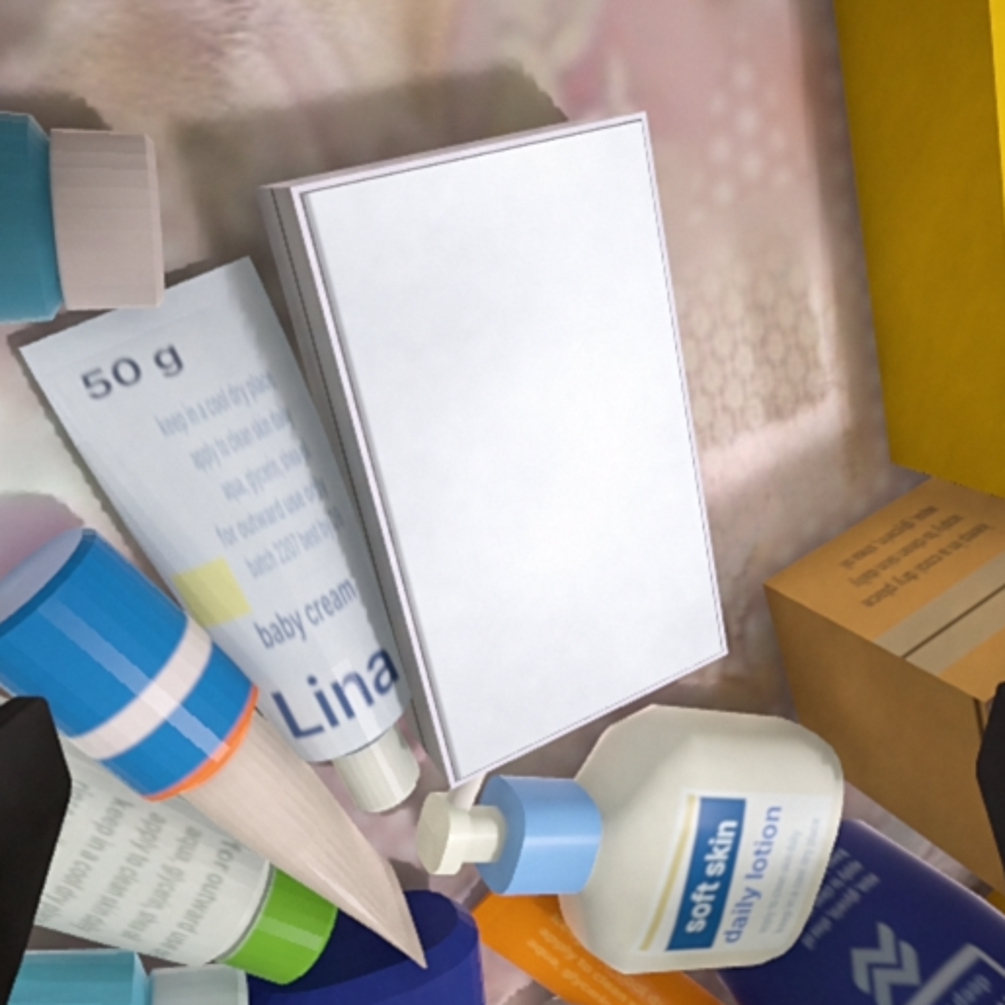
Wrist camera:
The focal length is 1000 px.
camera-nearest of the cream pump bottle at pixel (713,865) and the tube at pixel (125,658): The tube.
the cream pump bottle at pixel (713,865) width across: 78 mm.
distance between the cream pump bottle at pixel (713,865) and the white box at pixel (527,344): 178 mm.
